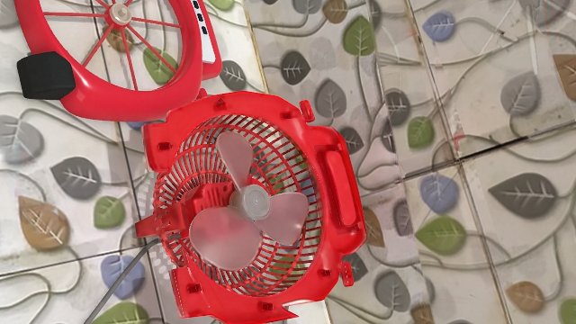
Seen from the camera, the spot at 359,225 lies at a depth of 70.6cm.
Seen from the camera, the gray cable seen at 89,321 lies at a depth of 54.1cm.
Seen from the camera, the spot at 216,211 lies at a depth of 59.4cm.
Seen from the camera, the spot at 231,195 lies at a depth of 63.0cm.
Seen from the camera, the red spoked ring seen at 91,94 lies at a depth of 58.6cm.
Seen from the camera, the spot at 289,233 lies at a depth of 64.7cm.
